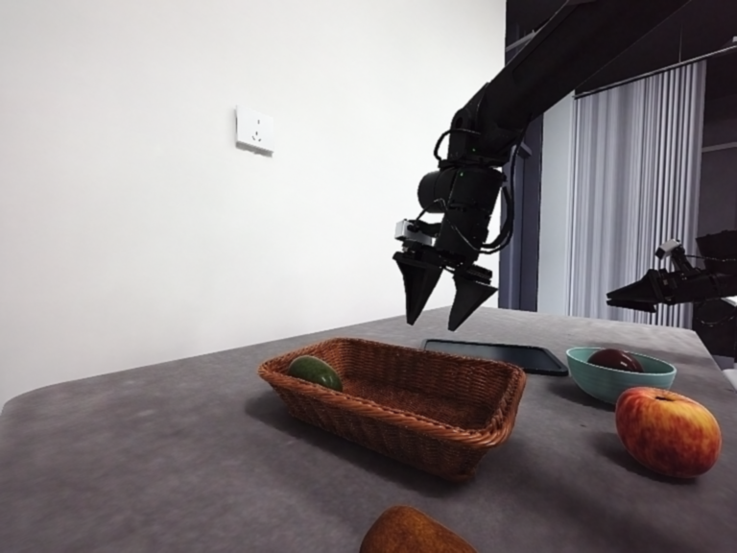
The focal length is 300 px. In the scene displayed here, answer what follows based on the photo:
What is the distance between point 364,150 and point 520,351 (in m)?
0.735

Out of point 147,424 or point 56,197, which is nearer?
point 147,424

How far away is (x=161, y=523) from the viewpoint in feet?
0.727

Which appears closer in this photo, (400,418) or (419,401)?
(400,418)

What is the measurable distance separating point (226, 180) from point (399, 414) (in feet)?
2.030

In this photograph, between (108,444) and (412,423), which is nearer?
(412,423)

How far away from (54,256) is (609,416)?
2.752ft

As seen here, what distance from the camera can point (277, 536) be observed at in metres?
0.212

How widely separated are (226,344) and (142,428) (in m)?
0.326

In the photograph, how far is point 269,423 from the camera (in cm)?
36.0

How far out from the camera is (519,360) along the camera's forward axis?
59.0cm

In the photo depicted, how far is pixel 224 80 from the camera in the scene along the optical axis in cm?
64.4

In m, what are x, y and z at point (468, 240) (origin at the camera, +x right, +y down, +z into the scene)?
(0.121, -0.043, 0.359)

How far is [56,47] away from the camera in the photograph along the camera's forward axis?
0.464 metres

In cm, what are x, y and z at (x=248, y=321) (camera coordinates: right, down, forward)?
(-28.3, 10.5, 70.2)

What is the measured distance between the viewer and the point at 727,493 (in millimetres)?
255

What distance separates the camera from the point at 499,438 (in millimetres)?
227
